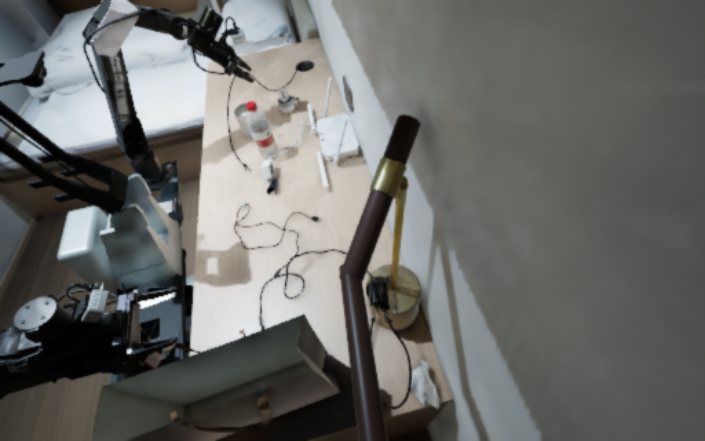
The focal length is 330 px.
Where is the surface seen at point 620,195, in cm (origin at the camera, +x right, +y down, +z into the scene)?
(14.3, -1.4, 17.8)

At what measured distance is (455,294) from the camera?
506 millimetres

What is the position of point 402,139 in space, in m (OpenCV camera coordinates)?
(0.064, -0.103, 0.429)

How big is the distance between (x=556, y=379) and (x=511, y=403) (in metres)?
0.136

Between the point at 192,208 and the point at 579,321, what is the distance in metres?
2.180

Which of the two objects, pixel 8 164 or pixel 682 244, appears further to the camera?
pixel 8 164

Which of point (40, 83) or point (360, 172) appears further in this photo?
point (360, 172)

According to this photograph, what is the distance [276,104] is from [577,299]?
1318 millimetres

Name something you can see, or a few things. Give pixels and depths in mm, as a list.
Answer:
- white router (335, 134): 1142 mm
- gift bag (193, 392): 669 mm
- clear water bottle (265, 148): 1101 mm

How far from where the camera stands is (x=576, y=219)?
0.215 meters

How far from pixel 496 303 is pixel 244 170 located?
969 millimetres

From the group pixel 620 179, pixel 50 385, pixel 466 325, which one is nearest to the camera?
pixel 620 179

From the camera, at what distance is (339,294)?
836 mm

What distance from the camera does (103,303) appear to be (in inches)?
21.48

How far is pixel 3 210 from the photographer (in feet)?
6.421

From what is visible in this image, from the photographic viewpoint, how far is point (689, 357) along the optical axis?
163 millimetres

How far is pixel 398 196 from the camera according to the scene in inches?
18.99

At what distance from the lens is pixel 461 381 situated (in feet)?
1.933
